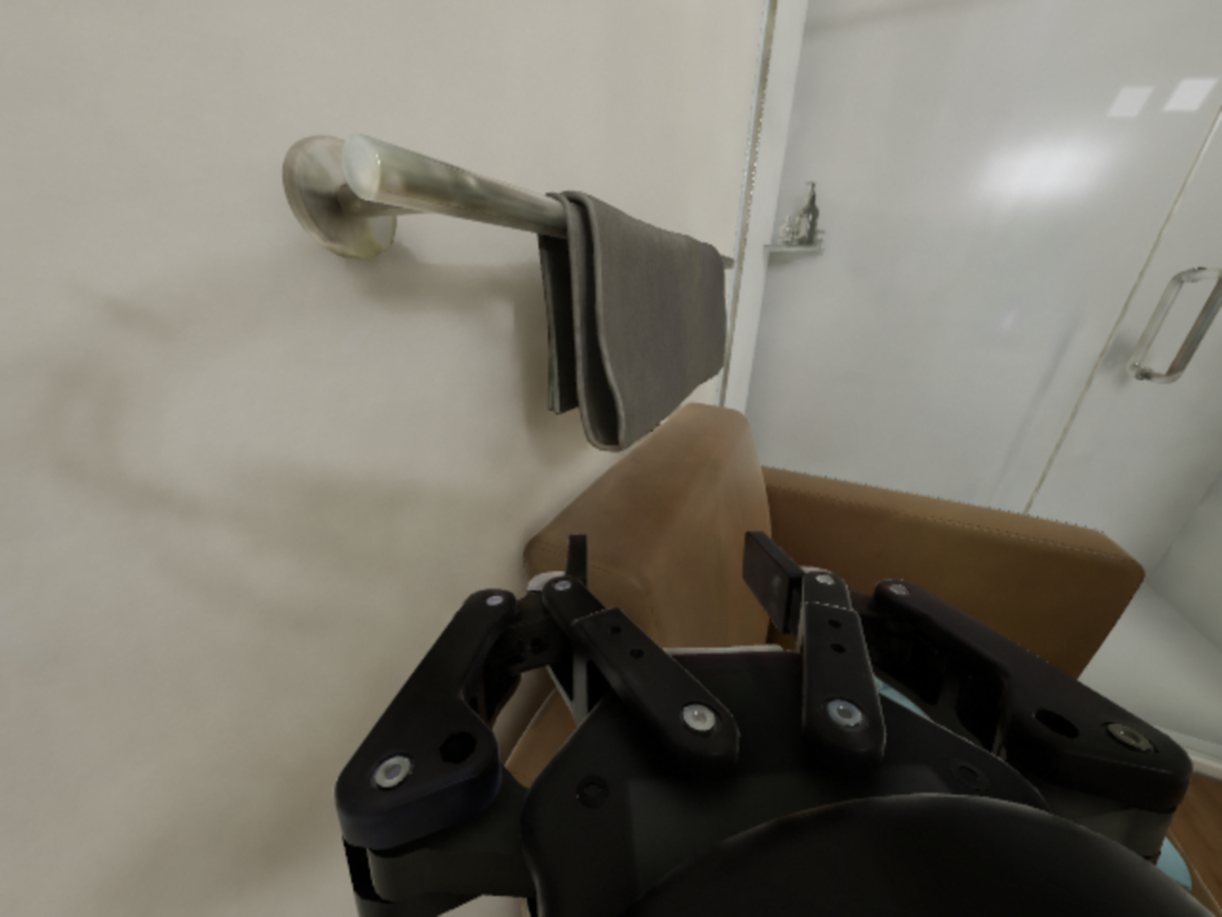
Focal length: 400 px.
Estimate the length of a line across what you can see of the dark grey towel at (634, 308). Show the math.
Real size ≈ 15.9 cm
Opposite edges: (628, 216), (643, 435)
Size in the image = sqrt((643 - 628)^2 + (435 - 216)^2) = 220 px
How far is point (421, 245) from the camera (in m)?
0.23
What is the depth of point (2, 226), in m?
0.12
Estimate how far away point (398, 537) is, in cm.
25.8
